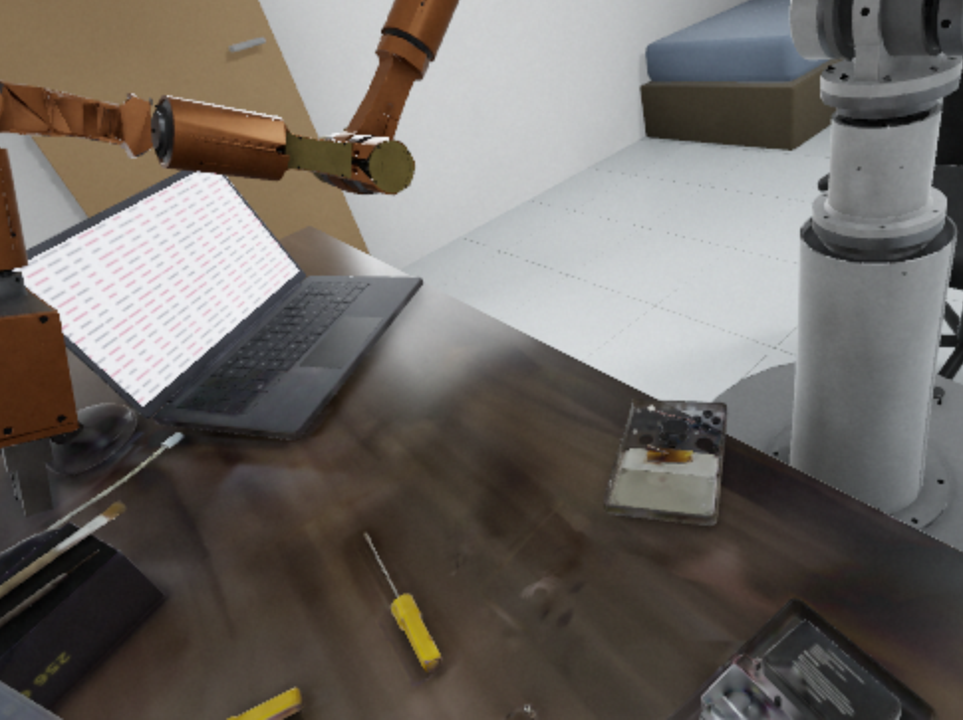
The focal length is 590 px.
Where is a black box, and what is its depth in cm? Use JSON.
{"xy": [54, 665], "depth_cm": 42.4}
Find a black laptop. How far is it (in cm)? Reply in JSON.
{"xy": [183, 274], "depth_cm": 75.2}
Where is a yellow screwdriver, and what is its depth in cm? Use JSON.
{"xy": [400, 609], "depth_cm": 41.1}
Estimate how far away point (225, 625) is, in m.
0.452
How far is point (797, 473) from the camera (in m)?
0.450
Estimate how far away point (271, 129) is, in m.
0.528
